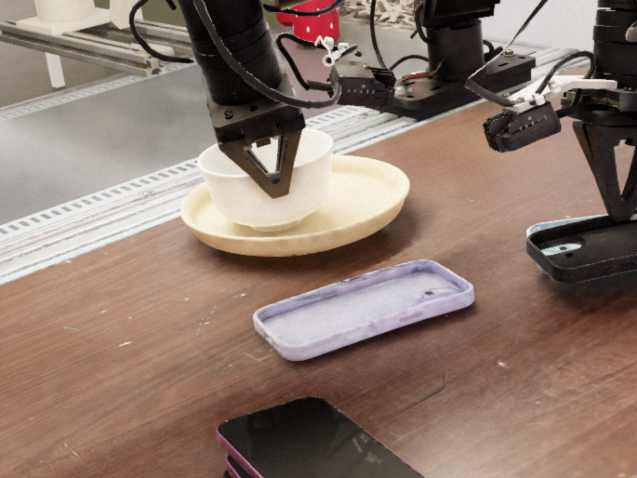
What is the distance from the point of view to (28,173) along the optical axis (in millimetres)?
1244

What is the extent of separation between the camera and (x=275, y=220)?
96.8 cm

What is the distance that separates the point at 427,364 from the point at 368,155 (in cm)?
44.0

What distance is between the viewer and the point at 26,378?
2.675 feet

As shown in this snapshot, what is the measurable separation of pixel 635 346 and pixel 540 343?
6.1 cm

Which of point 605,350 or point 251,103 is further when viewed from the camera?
point 251,103

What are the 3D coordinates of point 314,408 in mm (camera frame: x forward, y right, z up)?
(688, -2, -100)

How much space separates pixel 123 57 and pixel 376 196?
2.256ft

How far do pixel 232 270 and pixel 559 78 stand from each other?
0.982ft

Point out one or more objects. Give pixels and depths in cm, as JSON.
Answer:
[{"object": "black phone case", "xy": [603, 247], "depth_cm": 85.7}, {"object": "lavender phone case", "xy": [325, 320], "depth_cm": 83.7}]

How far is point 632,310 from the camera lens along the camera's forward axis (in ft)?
2.651

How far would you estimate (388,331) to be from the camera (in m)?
0.819

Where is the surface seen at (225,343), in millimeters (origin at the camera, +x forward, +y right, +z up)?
(830, -66, -74)

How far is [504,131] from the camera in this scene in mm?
843

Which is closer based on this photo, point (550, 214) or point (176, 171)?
point (550, 214)

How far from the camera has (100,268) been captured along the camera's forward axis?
0.985 metres

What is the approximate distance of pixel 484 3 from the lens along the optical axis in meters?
1.259

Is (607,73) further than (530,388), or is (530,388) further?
(607,73)
